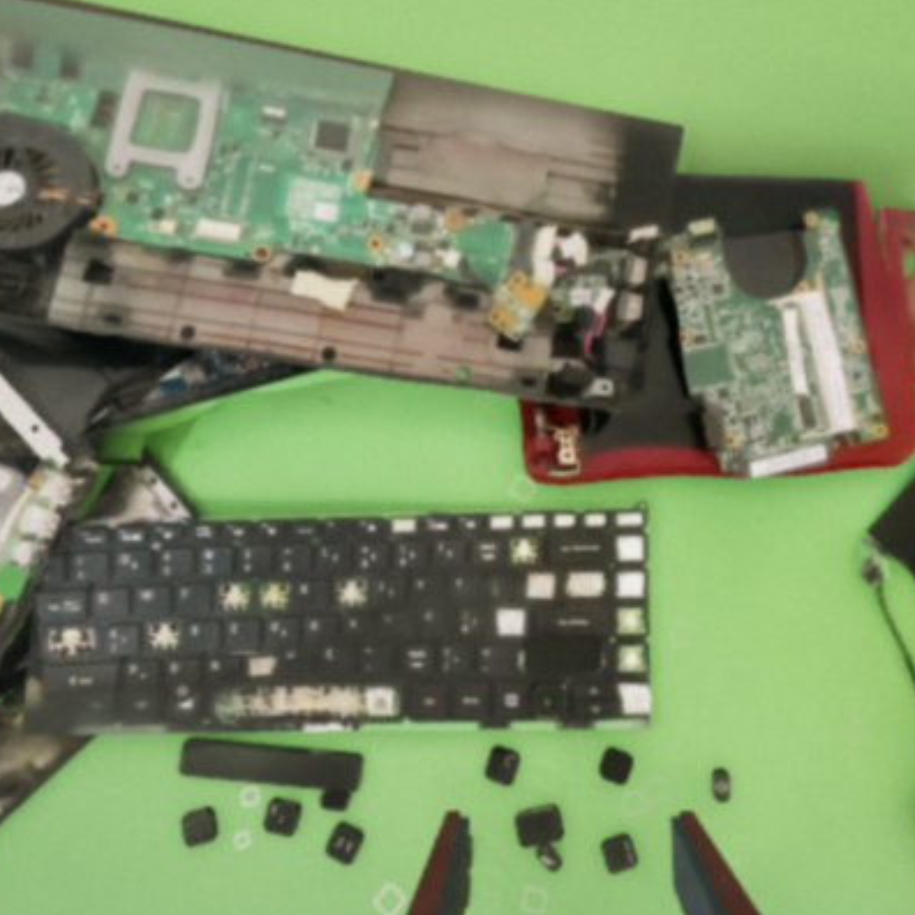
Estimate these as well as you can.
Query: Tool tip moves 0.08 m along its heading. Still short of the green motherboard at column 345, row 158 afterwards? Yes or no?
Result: no
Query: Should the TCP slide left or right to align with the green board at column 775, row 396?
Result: right
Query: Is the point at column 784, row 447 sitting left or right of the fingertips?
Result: right
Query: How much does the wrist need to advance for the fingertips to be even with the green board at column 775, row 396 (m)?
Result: 0.083 m
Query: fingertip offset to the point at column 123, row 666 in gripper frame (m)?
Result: 0.213 m to the left, 0.023 m up, 0.093 m forward
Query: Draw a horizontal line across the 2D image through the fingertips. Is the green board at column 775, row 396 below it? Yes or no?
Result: no
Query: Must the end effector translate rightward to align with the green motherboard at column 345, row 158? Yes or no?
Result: no
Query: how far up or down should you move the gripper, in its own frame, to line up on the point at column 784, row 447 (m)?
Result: 0.131 m up
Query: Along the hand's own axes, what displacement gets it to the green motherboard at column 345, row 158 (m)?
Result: 0.100 m to the left, 0.265 m up, 0.048 m forward
